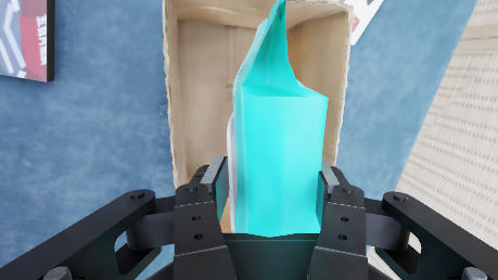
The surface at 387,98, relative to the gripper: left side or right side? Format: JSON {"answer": "right"}
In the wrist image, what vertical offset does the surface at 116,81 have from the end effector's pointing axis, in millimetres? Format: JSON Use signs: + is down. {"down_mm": -33}
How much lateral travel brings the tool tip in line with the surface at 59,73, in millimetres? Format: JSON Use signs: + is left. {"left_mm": 218}
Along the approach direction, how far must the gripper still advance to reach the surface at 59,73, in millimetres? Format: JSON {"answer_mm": 172}
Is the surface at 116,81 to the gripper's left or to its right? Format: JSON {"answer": "left"}
